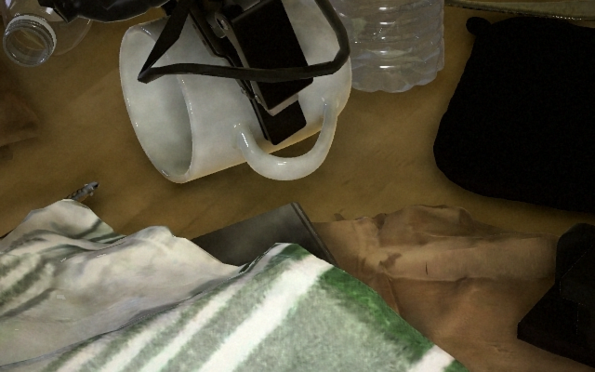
The estimated depth of the spot at pixel [479, 199] from the camera is one hundred fourteen centimetres.
The camera is separated from the spot at pixel [271, 233] by one hundred eight centimetres.
Looking through the camera, the spot at pixel [11, 116] is about one hundred twenty centimetres away.
Comparing the spot at pixel [75, 290] and the spot at pixel [119, 9], the more distant object is the spot at pixel [75, 290].
From where the picture was taken, the spot at pixel [242, 167] is about one hundred seventeen centimetres away.
Taking depth into account, the spot at pixel [11, 116] and the spot at pixel [41, 283] are sixteen centimetres apart.
The segment joining the spot at pixel [271, 233] and the spot at pixel [75, 290] has a length of ten centimetres.
